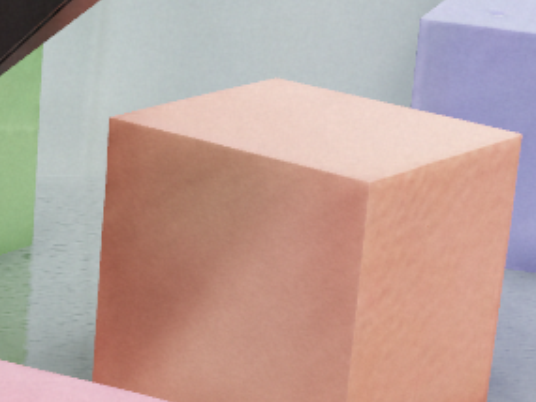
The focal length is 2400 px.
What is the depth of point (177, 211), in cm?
47.0
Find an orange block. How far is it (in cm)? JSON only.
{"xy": [245, 316], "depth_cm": 46.6}
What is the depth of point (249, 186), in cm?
45.9
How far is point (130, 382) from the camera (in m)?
0.487
